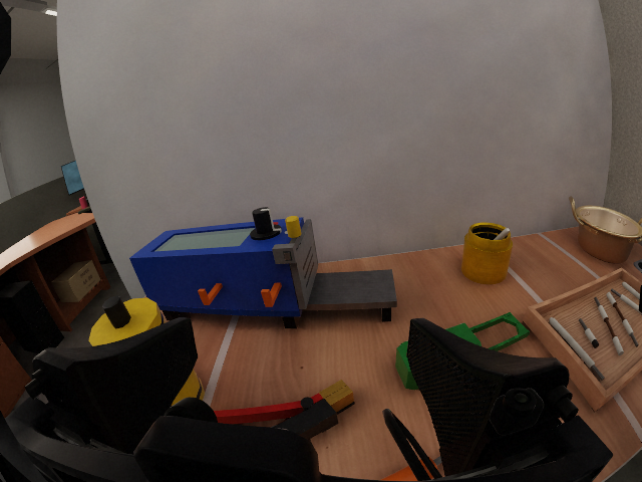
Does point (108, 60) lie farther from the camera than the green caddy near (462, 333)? Yes.
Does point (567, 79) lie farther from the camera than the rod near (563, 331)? Yes.
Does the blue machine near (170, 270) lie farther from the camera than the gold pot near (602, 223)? No.
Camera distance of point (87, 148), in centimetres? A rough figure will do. 40
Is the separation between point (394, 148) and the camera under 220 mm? No.
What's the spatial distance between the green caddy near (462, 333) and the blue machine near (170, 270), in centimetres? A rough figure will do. 36
